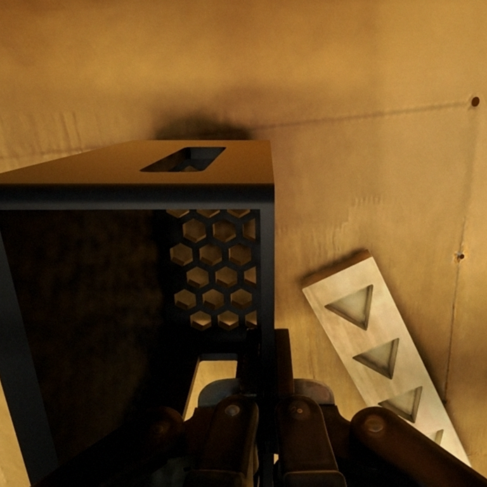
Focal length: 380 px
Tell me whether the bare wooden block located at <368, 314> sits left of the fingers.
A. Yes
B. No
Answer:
B
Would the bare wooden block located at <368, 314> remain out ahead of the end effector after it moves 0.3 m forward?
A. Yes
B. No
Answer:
B
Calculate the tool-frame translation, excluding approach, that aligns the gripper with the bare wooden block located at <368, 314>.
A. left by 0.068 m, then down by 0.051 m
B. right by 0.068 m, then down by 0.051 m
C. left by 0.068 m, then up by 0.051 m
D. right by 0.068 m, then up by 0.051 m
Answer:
B
